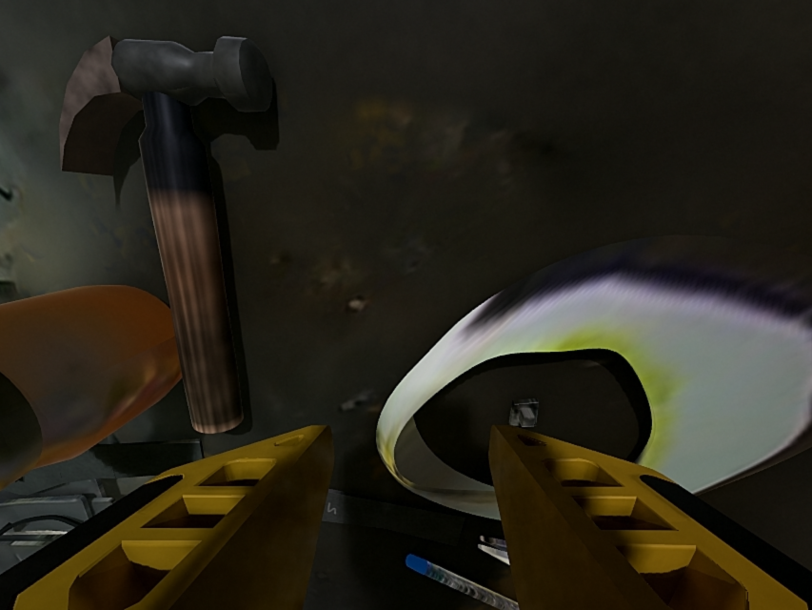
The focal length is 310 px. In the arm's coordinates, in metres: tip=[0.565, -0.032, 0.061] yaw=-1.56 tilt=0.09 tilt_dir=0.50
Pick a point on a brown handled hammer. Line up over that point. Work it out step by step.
Brown handled hammer: at (128, 86)
Going straight down, the gripper lands at: (421, 325)
Error right in the image: about -0.125 m
Error up in the image: about 0.117 m
Image right, in the arm's axes = (cos(yaw), sin(yaw)) = (cos(-1.56), sin(-1.56)) = (0.011, -1.000)
Image up, in the arm's axes = (-sin(yaw), cos(yaw)) = (1.000, 0.011)
Move = error right * image right + error up * image up = -0.125 * (0.011, -1.000) + 0.117 * (1.000, 0.011) = (0.116, 0.126) m
Goal = tip + move = (0.565, -0.032) + (0.116, 0.126) = (0.681, 0.094) m
Length of the move = sqrt(0.116^2 + 0.126^2) = 0.171 m
Lined up to begin with (within 0.02 m)? 0.171 >= 0.02, so no
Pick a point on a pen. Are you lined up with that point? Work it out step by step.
Pen: at (429, 568)
Going straight down, the gripper lands at: (421, 325)
Error right in the image: about 0.005 m
Error up in the image: about -0.188 m
Image right, in the arm's axes = (cos(yaw), sin(yaw)) = (cos(-1.56), sin(-1.56)) = (0.011, -1.000)
Image up, in the arm's axes = (-sin(yaw), cos(yaw)) = (1.000, 0.011)
Move = error right * image right + error up * image up = 0.005 * (0.011, -1.000) + (-0.188) * (1.000, 0.011) = (-0.188, -0.007) m
Goal = tip + move = (0.565, -0.032) + (-0.188, -0.007) = (0.377, -0.039) m
Length of the move = sqrt((-0.188)^2 + (-0.007)^2) = 0.188 m
Lined up (within 0.02 m)? 0.188 >= 0.02, so no
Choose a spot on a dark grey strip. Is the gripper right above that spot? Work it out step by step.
Dark grey strip: at (412, 516)
Going straight down, the gripper lands at: (421, 325)
Error right in the image: about -0.008 m
Error up in the image: about -0.141 m
Image right, in the arm's axes = (cos(yaw), sin(yaw)) = (cos(-1.56), sin(-1.56)) = (0.011, -1.000)
Image up, in the arm's axes = (-sin(yaw), cos(yaw)) = (1.000, 0.011)
Move = error right * image right + error up * image up = -0.008 * (0.011, -1.000) + (-0.141) * (1.000, 0.011) = (-0.141, 0.006) m
Goal = tip + move = (0.565, -0.032) + (-0.141, 0.006) = (0.424, -0.026) m
Length of the move = sqrt((-0.141)^2 + 0.006^2) = 0.141 m
Lined up (within 0.02 m)? 0.141 >= 0.02, so no
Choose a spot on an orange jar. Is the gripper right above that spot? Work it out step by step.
Orange jar: at (75, 380)
Going straight down, the gripper lands at: (421, 325)
Error right in the image: about -0.141 m
Error up in the image: about 0.000 m
Image right, in the arm's axes = (cos(yaw), sin(yaw)) = (cos(-1.56), sin(-1.56)) = (0.011, -1.000)
Image up, in the arm's axes = (-sin(yaw), cos(yaw)) = (1.000, 0.011)
Move = error right * image right + error up * image up = -0.141 * (0.011, -1.000) + 0.000 * (1.000, 0.011) = (-0.002, 0.141) m
Goal = tip + move = (0.565, -0.032) + (-0.002, 0.141) = (0.563, 0.109) m
Length of the move = sqrt((-0.002)^2 + 0.141^2) = 0.141 m
Lined up (within 0.02 m)? 0.141 >= 0.02, so no
